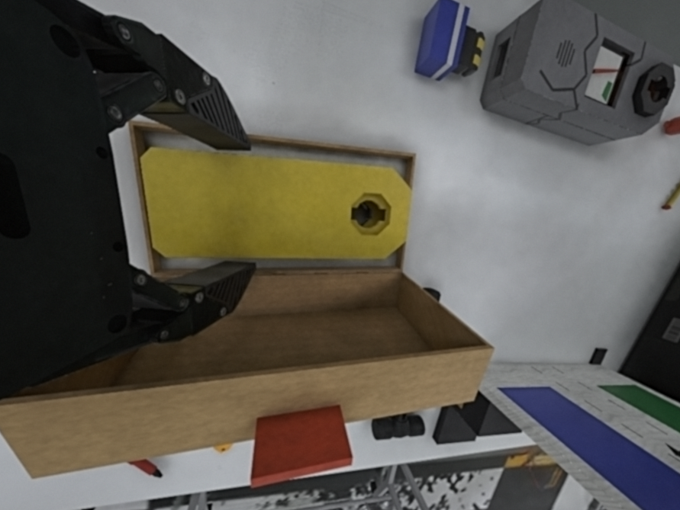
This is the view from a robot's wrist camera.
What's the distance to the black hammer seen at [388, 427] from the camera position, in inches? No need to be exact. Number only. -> 11
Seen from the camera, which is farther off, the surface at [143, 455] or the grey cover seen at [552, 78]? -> grey cover seen at [552, 78]
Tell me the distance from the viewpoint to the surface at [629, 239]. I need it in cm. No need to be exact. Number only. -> 34
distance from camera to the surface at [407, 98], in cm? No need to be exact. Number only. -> 23
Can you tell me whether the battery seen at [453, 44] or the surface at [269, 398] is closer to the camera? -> surface at [269, 398]
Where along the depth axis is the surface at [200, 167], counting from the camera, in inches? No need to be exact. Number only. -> 6
